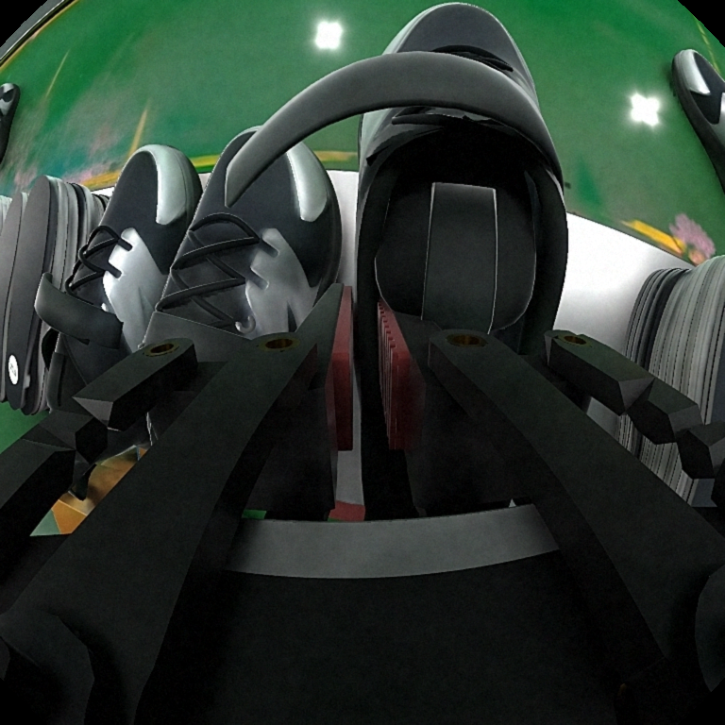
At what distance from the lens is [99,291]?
0.480 ft

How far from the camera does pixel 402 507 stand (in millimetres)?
69

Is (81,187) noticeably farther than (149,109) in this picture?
No

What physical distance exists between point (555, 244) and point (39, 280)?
30.8cm

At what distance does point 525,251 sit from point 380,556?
0.258 ft

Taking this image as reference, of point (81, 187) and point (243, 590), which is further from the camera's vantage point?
point (81, 187)

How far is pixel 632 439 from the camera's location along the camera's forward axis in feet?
0.595

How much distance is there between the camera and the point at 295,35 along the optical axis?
0.196 metres

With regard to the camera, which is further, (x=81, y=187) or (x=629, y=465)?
(x=81, y=187)

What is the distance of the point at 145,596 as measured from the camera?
1.1cm

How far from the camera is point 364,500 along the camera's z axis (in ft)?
0.244

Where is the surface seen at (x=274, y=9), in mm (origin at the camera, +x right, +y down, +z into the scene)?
(-90, -360, 190)

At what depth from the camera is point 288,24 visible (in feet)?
0.634

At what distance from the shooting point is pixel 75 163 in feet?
0.794

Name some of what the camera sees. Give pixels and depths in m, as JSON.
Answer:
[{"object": "dark grey insole", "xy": [712, 352], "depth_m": 0.107}]

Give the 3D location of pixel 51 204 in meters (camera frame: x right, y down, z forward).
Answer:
(-0.231, -0.117, 0.147)

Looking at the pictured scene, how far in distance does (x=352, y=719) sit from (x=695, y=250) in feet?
1.230

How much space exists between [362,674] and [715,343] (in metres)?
0.214
